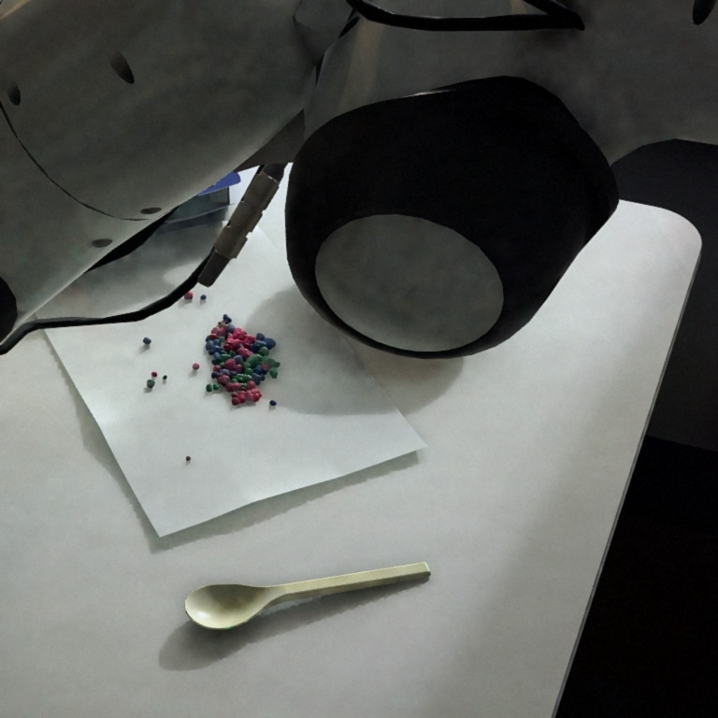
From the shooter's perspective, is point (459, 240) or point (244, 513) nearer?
point (459, 240)

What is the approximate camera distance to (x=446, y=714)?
1005mm

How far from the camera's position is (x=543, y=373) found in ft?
4.02

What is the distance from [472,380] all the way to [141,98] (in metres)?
0.58

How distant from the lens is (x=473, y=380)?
1219mm

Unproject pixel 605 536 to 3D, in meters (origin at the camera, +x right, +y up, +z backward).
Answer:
(0.149, -0.107, -1.111)

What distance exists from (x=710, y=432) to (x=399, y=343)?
0.97 metres

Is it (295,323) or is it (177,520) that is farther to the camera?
(295,323)

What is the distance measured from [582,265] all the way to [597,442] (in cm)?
18.8

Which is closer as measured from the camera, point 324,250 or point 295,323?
point 324,250

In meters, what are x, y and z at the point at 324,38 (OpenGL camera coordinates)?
(-0.013, 0.118, -0.673)

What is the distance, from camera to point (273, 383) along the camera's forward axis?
121.1 cm

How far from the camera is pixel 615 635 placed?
1.81 meters

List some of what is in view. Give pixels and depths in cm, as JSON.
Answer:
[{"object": "cream spoon", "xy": [234, 606], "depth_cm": 105.9}]

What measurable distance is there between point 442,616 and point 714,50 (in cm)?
52.9

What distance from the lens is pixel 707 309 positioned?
5.540ft

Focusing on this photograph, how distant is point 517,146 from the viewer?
61.3 cm

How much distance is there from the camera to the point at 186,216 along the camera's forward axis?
132.2 cm
